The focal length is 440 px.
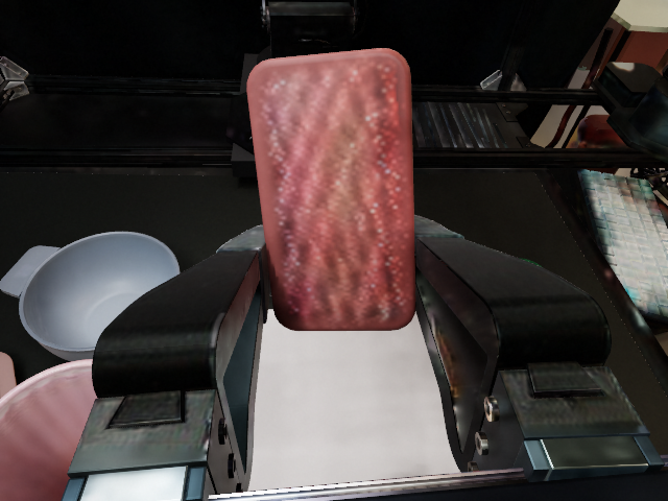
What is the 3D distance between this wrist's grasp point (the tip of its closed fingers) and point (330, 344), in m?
0.26

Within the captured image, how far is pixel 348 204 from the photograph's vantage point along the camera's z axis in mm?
119

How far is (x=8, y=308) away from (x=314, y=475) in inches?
12.38

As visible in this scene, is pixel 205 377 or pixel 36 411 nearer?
pixel 205 377

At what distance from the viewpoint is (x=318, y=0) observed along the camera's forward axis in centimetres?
48.8

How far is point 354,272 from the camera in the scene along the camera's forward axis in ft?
0.41

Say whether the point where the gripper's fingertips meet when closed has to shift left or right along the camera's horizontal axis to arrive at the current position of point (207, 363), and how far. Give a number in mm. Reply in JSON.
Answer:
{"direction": "left", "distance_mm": 20}

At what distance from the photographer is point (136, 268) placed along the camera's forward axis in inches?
16.50

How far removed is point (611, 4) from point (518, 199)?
38.5cm

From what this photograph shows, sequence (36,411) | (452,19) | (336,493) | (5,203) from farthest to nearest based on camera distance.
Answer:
(452,19) > (5,203) > (36,411) > (336,493)

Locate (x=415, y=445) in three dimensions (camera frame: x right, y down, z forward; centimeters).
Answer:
(6.3, 14.9, 33.5)

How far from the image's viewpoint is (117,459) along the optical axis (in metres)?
0.06

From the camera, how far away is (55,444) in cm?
27.2

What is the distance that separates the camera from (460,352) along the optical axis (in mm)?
113

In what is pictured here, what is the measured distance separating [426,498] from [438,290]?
53 millimetres

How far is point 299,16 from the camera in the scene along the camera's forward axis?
0.46m

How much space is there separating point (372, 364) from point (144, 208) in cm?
31.1

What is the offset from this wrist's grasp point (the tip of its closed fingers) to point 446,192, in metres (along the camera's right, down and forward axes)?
(0.142, -0.064, 0.401)

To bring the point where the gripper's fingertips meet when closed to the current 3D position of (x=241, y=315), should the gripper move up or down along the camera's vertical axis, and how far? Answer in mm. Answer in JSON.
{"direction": "down", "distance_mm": 23}

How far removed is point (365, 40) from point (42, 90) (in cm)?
48.8

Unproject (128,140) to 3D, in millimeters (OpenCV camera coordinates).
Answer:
(-271, -146, 580)

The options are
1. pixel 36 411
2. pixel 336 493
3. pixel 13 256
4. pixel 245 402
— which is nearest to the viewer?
pixel 336 493

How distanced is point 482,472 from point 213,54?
29.03 inches

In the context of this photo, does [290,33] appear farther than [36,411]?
Yes

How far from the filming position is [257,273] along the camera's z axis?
4.68 inches

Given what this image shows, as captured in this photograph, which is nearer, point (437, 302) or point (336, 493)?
point (336, 493)

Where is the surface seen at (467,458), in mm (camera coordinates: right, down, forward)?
(30, 47, 99)
